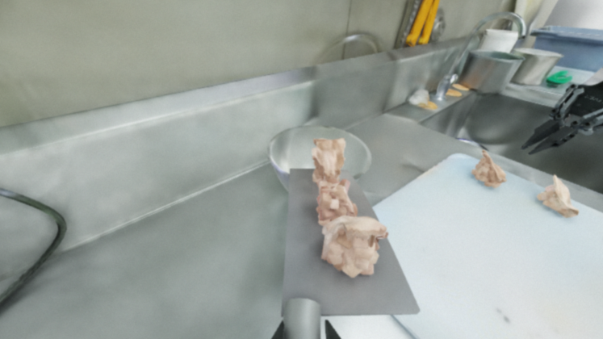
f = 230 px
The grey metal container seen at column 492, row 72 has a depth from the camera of 826 millimeters.
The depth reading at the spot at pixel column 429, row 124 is 714 millimeters.
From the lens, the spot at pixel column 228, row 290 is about 269 millimeters away.
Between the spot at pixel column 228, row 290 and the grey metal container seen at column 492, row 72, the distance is 1067 millimeters.
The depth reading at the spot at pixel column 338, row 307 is 147 millimeters.
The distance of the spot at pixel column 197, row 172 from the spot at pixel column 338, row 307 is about 314 millimeters.
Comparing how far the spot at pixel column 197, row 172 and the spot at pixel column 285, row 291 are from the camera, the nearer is the spot at pixel column 285, row 291.
